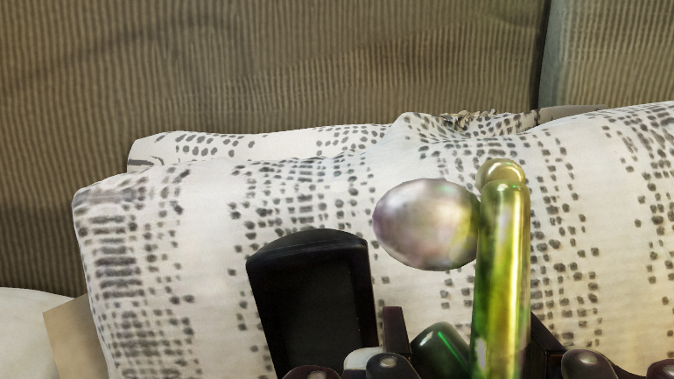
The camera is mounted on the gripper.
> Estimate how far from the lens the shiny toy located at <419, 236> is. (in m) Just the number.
0.138
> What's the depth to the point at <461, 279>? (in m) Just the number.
0.251
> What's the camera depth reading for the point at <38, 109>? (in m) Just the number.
0.423
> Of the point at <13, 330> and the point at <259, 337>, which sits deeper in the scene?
point at <13, 330>
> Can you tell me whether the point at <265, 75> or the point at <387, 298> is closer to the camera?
point at <387, 298>
